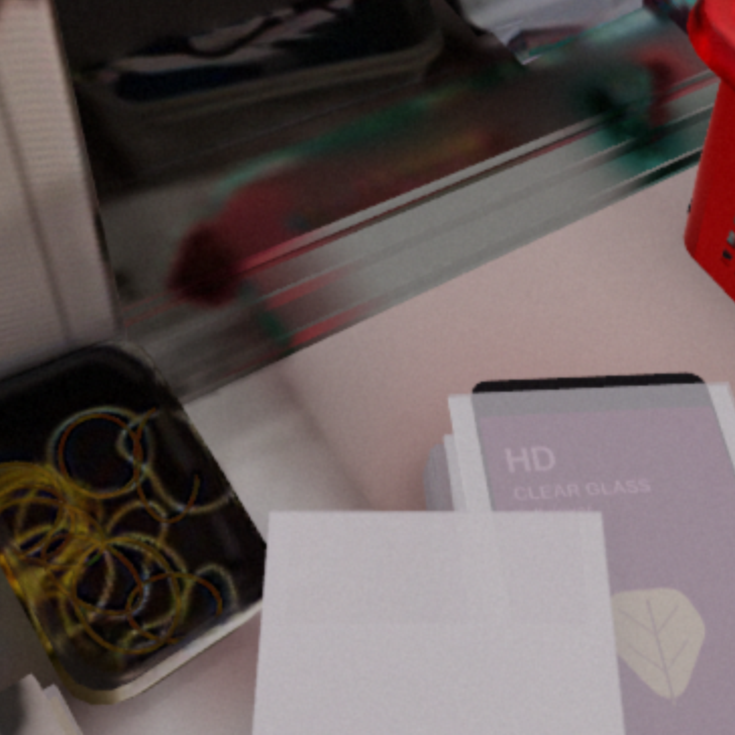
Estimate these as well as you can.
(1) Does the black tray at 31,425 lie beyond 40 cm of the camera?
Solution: No.
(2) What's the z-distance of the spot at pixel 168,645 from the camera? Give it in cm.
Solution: 24 cm.
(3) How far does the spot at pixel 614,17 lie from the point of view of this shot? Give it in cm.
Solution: 44 cm.
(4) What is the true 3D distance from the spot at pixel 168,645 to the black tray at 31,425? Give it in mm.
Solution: 79 mm.
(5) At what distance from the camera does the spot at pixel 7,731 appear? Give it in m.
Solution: 0.21 m.
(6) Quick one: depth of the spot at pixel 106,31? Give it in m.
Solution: 0.37 m.
